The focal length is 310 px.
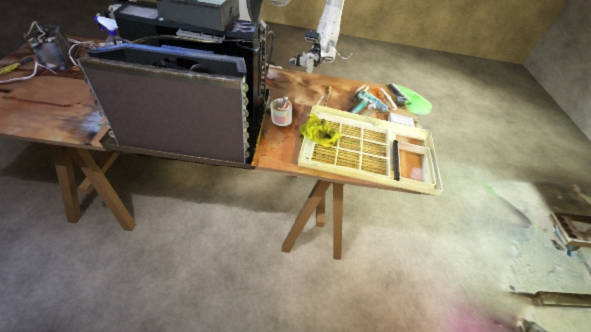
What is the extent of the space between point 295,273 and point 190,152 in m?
0.92

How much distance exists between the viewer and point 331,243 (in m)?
1.82

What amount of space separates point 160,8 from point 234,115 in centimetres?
46.3

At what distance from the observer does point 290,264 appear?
5.570 feet

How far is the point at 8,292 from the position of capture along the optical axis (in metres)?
1.44

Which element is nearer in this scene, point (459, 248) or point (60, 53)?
point (60, 53)

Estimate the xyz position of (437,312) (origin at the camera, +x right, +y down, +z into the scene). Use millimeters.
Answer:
(736, 759, 1608)

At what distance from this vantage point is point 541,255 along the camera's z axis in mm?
1934

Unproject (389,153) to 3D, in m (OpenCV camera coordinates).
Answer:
(0.380, -0.052, 1.251)

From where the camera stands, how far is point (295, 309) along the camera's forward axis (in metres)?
1.54

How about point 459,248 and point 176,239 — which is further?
point 459,248

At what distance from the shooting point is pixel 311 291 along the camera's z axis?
63.36 inches

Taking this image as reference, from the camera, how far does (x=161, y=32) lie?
109.6 centimetres

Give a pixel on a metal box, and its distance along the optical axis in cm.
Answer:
(56, 56), 136.7 cm

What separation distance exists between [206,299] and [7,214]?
1.18 meters

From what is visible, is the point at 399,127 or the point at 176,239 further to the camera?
the point at 176,239

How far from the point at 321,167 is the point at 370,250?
892 mm

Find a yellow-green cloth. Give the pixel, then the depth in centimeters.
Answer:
(322, 138), 123.1 centimeters

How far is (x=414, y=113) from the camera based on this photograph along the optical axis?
4.963ft
